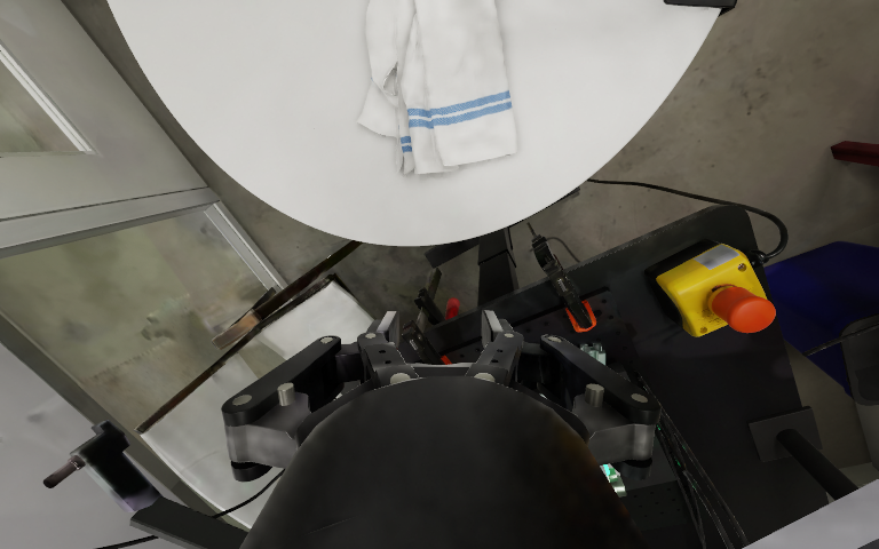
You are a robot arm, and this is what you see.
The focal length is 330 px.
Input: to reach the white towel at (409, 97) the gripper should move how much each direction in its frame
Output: 44 mm to the left, 222 mm up and 311 mm forward
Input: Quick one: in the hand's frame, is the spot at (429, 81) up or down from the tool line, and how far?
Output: 242 mm up
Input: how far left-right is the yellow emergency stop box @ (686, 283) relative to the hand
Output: 260 mm to the right
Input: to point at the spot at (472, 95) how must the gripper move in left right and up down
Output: 46 mm to the right and 225 mm up
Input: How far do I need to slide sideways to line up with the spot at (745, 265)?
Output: 309 mm to the right
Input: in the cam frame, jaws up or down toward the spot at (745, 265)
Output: up
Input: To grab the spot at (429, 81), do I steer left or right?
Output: left
